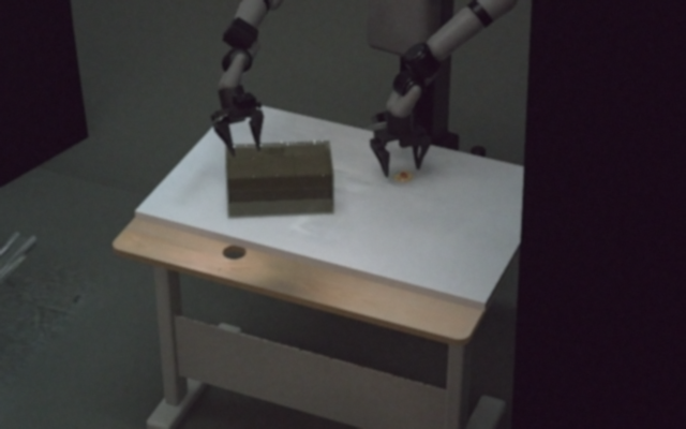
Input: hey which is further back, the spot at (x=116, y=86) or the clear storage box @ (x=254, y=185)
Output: I'd go with the spot at (x=116, y=86).
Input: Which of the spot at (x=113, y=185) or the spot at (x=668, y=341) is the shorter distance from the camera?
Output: The spot at (x=668, y=341).
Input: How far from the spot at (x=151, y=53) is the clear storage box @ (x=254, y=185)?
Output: 1.89m
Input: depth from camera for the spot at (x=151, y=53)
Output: It's about 5.14m away.
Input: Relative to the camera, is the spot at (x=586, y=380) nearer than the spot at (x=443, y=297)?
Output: yep
